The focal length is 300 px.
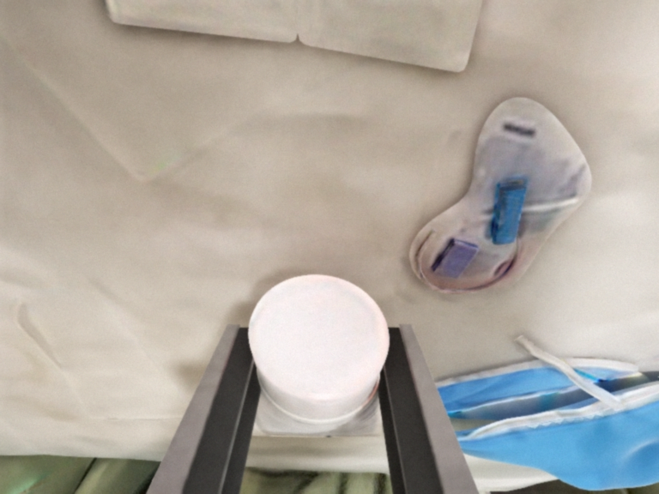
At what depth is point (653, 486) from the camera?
0.997 ft

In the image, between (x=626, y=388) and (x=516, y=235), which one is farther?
(x=626, y=388)

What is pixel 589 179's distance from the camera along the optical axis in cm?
12.8

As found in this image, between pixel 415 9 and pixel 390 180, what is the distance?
58mm

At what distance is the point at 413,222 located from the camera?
14.3cm

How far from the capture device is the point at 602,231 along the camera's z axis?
14.7 centimetres

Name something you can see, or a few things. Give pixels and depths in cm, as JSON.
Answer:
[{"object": "butterfly needle pack", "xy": [470, 256], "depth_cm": 14.7}]

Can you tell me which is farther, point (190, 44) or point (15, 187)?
point (15, 187)

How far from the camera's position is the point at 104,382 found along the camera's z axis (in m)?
0.220

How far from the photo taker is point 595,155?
0.125m

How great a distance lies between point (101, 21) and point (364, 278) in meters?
0.145

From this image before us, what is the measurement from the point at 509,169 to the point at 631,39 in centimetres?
5.2

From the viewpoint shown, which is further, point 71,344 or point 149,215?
point 71,344

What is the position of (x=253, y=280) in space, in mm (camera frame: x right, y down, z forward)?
(-41, 18, 163)

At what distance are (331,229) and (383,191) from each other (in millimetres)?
30

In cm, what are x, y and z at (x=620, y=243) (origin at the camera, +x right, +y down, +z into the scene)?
(14.6, -0.2, 15.1)

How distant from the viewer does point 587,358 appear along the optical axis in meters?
0.205

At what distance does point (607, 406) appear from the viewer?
7.72 inches
